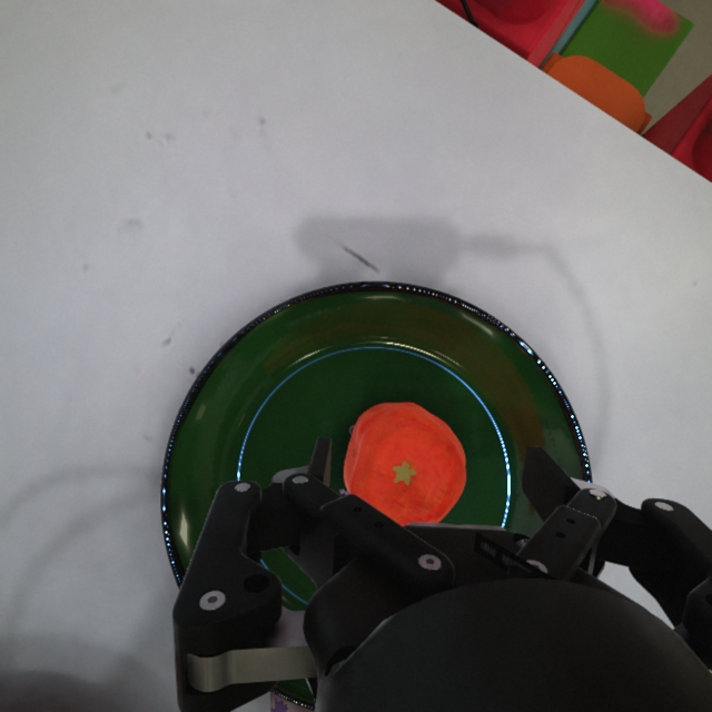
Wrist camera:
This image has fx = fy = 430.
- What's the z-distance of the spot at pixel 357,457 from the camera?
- Close to 21.3 centimeters.
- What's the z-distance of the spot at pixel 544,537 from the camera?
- Close to 11.6 centimeters.
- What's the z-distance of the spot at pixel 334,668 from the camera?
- Close to 8.5 centimeters.
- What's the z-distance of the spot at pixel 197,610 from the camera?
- Close to 9.3 centimeters.
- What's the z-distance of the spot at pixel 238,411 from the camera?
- Close to 24.8 centimeters.
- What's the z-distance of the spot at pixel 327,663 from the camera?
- Close to 8.6 centimeters.
